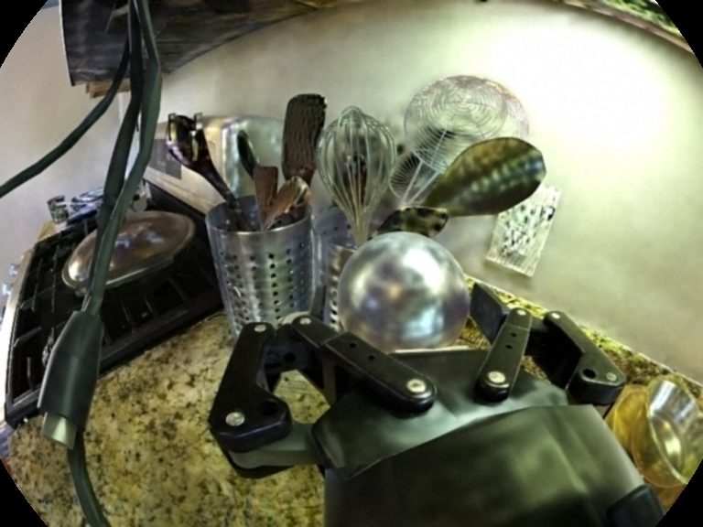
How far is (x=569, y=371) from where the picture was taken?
0.294 ft

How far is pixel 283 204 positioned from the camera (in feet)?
0.72

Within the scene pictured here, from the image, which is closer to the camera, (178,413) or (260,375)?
(260,375)

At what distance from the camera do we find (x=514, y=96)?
0.741 feet

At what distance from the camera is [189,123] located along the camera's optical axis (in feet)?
0.85

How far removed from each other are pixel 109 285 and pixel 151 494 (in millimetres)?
235

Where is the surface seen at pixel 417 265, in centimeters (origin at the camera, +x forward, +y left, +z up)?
(14.2, -3.5, -0.1)

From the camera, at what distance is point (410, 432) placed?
0.06 meters

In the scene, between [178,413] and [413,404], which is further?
[178,413]

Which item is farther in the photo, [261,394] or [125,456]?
[125,456]

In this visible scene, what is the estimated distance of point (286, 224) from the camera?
363 millimetres

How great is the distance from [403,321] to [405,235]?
5.3 centimetres

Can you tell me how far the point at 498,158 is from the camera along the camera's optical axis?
0.17 metres

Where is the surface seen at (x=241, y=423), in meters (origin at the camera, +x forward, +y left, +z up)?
(0.060, 0.029, -0.042)

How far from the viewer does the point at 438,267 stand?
0.14 m

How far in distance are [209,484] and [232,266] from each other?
228mm

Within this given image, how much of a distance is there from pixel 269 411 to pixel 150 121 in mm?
94
